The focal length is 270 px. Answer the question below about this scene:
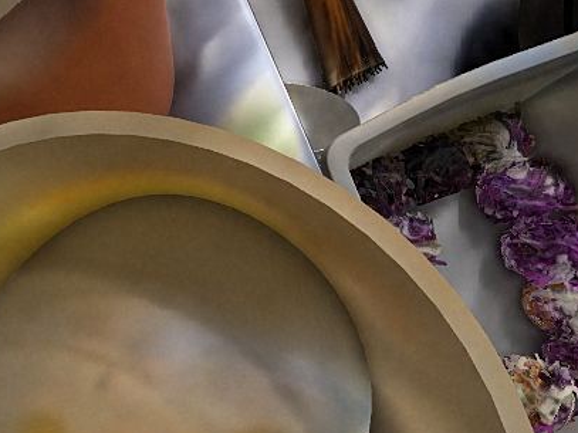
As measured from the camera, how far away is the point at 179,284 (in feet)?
0.333

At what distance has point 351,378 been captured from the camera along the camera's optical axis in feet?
0.356

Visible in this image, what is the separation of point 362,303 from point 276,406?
0.058 metres

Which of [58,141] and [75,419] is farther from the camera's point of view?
[75,419]

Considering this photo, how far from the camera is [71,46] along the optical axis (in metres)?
0.068

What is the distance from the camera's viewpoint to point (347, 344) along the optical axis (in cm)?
10.9

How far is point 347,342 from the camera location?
0.109 m

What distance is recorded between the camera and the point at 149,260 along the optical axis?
0.098 metres

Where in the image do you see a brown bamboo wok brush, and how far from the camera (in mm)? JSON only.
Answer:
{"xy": [345, 57], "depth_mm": 316}

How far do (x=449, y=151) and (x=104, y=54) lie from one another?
315 millimetres

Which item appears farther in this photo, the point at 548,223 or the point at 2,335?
the point at 548,223

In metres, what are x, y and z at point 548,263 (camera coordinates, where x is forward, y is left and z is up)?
(0.335, -0.247, -0.047)

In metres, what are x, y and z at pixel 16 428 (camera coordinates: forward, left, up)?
(0.081, 0.105, -0.081)

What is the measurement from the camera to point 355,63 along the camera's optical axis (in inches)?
12.59

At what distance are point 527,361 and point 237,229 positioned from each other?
1.293 feet

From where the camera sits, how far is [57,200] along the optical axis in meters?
0.071

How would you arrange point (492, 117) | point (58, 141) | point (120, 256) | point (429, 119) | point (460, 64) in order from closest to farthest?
point (58, 141), point (120, 256), point (429, 119), point (492, 117), point (460, 64)

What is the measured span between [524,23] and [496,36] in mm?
32
